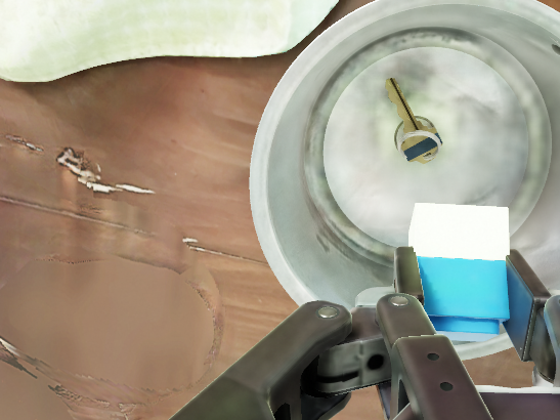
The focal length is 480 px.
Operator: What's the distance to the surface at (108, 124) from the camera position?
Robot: 28.8 centimetres
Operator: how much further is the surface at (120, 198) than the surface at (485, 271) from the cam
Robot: 15.5 centimetres
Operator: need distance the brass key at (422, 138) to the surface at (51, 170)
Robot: 20.7 centimetres
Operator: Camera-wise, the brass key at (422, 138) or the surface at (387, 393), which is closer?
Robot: the surface at (387, 393)
